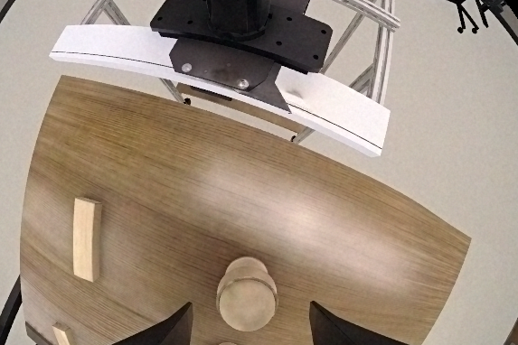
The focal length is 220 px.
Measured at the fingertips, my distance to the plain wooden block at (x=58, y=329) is 30.5 centimetres.
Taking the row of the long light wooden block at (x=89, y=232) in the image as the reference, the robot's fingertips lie below it.
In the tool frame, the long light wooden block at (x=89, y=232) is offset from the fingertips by 16.5 centimetres left, 4.0 centimetres up and 6.4 centimetres forward.
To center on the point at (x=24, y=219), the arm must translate left.
